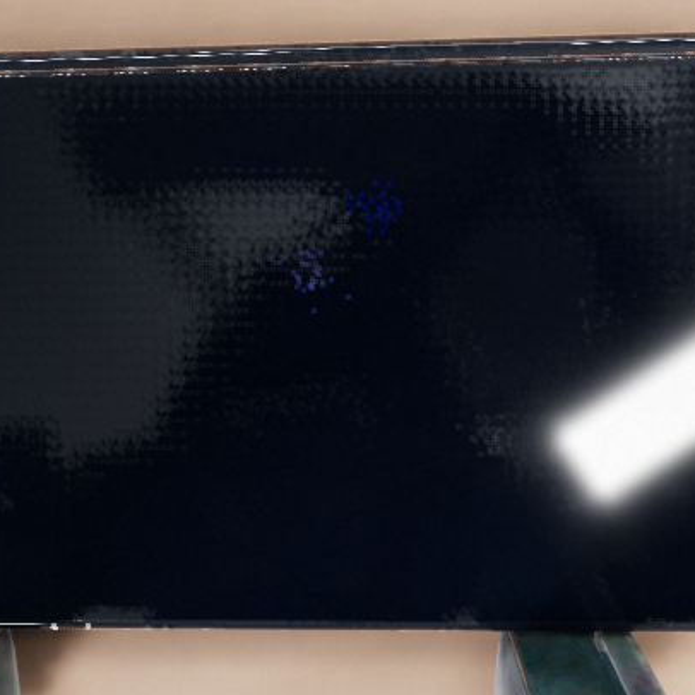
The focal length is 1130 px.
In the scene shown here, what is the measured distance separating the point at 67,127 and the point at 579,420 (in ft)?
0.236

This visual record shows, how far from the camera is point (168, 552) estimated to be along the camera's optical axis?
146 mm

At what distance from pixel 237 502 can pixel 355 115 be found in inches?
1.98

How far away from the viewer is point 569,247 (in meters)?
0.138

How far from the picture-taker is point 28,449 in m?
0.143

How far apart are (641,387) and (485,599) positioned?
1.32 inches

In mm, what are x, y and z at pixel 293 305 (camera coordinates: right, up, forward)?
(-7, 5, 140)

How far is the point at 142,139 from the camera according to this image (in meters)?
0.136

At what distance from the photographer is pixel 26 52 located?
5.40 inches

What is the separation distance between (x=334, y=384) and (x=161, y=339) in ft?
0.073

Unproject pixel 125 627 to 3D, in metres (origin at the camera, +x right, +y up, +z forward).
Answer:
(-0.030, -0.037, 0.148)

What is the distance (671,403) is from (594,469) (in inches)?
0.49

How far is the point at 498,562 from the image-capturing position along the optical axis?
0.478ft

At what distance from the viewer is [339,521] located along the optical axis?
5.70 inches

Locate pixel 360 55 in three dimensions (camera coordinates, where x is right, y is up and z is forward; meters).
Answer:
(0.001, 0.034, 0.136)

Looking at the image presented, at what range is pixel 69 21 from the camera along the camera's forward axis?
0.479 feet

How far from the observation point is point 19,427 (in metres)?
0.143
